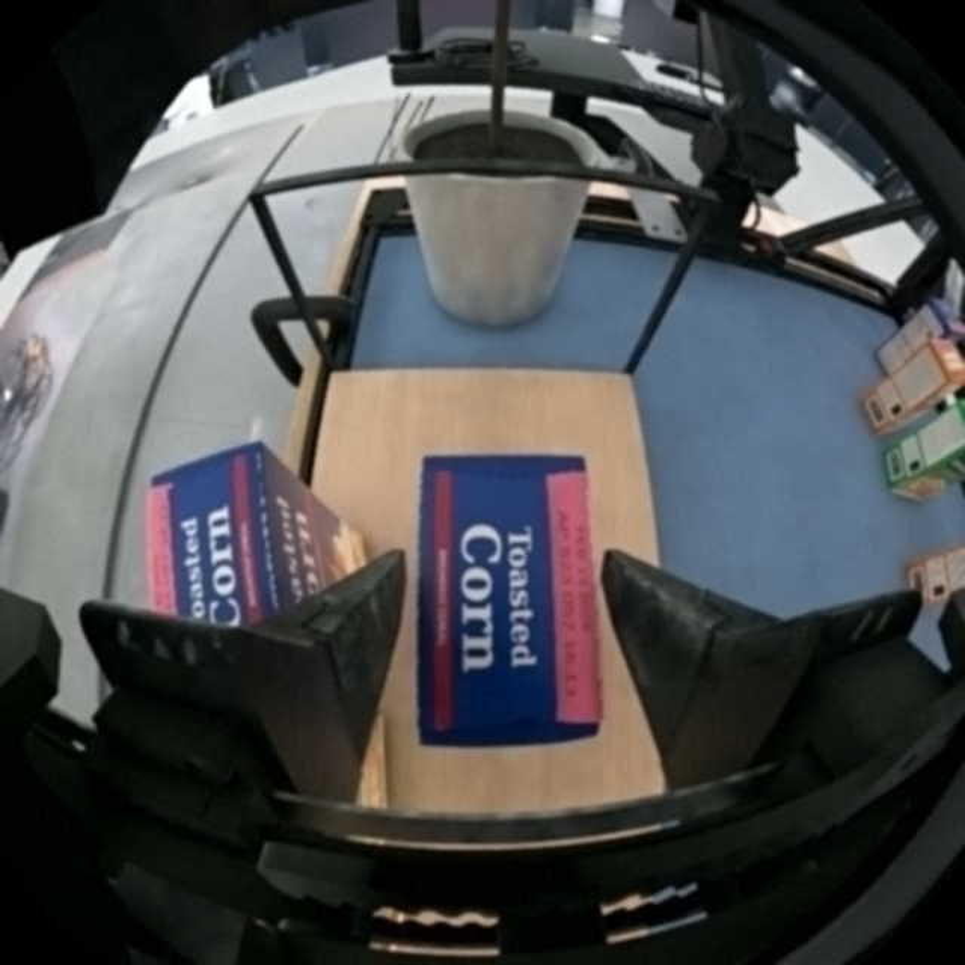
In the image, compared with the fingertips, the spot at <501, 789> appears lower.
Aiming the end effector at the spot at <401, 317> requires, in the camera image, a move up.
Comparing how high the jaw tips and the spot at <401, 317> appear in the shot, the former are lower.
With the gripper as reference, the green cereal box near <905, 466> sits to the right.
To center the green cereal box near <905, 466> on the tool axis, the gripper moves 16.1 inches right and 0.4 inches down.
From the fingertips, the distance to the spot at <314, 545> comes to 2.7 inches.
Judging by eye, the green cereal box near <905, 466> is 10.4 inches from the camera.
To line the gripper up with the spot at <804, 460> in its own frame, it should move 10.9 inches right and 0.6 inches down.
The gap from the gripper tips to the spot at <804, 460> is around 13.0 inches.
